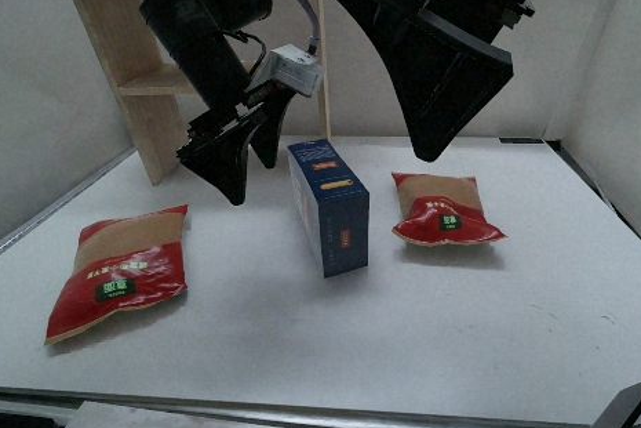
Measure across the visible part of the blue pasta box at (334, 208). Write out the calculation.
Real span ≈ 23.1 cm
Endpoints: (315, 140), (352, 270)
Span in the image = sqrt((352 - 315)^2 + (270 - 140)^2) = 135 px
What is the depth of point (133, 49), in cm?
65.8
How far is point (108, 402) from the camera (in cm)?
37.9
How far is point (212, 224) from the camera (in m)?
0.62
